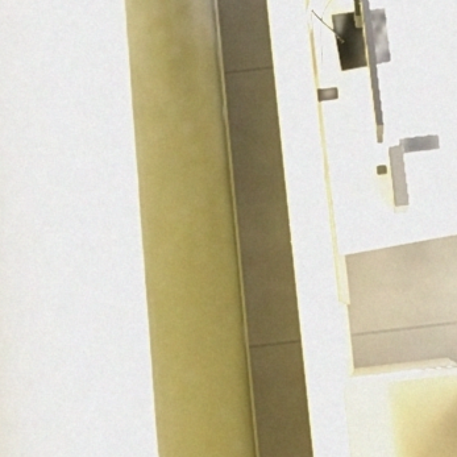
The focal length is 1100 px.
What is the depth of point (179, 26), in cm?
322.2
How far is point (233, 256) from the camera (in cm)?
383.5
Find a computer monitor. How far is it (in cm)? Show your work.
Position in the image: (354, 24)
Edge pixels: (337, 48), (389, 39)
Span in pixels = sqrt((389 - 337)^2 + (48 - 39)^2) = 53 px
Physical span ≈ 16.3 cm
Distance = focal length * physical span / span in pixels = 1100 * 16.3 / 53 = 338.3 cm
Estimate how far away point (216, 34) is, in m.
4.054
